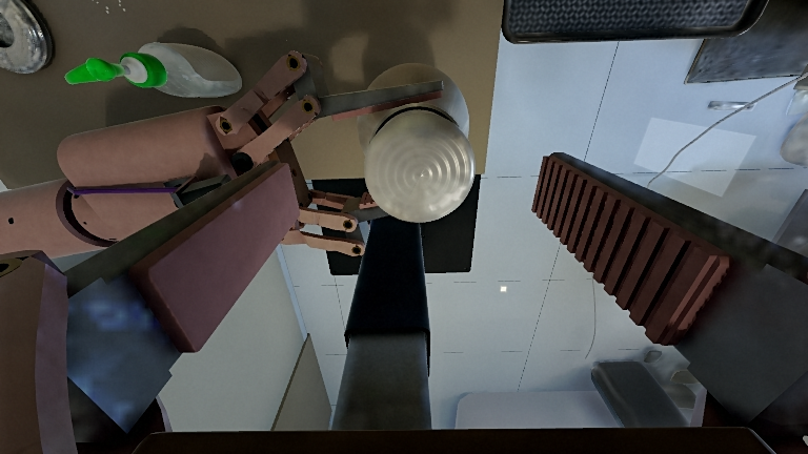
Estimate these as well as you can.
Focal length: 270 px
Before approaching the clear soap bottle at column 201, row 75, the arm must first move 225 millimeters left and 32 millimeters up.
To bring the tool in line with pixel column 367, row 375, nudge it left.
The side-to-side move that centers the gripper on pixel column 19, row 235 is 226 millimeters left.
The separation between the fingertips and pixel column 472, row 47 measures 344 millimeters.
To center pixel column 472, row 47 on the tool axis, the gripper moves 85 millimeters right and 63 millimeters up.
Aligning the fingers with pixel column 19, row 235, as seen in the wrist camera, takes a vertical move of 48 millimeters down.
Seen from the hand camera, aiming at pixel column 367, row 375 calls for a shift down.
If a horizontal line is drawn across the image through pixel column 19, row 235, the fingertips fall above it.
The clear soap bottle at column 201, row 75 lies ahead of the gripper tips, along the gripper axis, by 237 millimeters.
